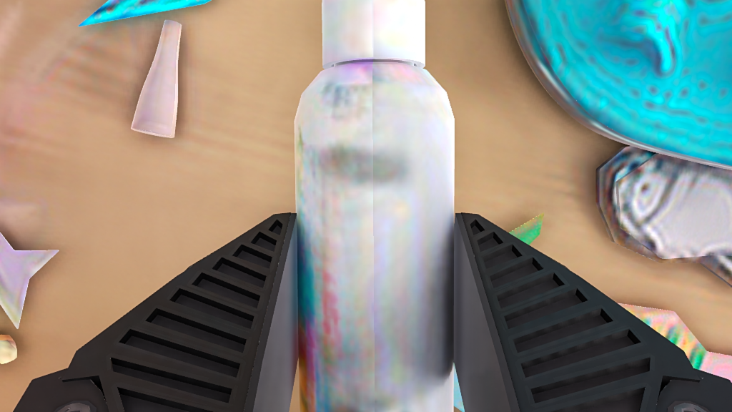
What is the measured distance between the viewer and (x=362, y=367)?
0.098 meters

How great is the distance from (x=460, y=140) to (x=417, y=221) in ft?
0.310

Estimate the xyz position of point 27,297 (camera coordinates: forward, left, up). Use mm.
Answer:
(189, 114, -31)

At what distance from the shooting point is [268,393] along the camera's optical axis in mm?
80

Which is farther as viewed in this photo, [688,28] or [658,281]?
[658,281]

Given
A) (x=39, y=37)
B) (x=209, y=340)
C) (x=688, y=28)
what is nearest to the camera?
(x=209, y=340)

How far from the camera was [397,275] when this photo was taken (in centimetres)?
9.7

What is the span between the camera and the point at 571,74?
15.8 centimetres

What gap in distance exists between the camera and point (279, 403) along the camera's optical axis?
90 millimetres

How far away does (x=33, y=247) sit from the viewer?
0.188 m

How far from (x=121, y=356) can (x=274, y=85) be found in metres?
0.124

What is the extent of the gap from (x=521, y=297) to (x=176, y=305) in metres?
0.053

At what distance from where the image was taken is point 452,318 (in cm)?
10.8

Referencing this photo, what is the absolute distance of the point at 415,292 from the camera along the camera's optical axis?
99 mm

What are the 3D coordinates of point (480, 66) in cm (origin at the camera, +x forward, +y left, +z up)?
(18.5, -3.8, 4.5)

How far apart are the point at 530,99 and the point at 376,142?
0.352 ft

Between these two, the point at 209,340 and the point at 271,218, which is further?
the point at 271,218
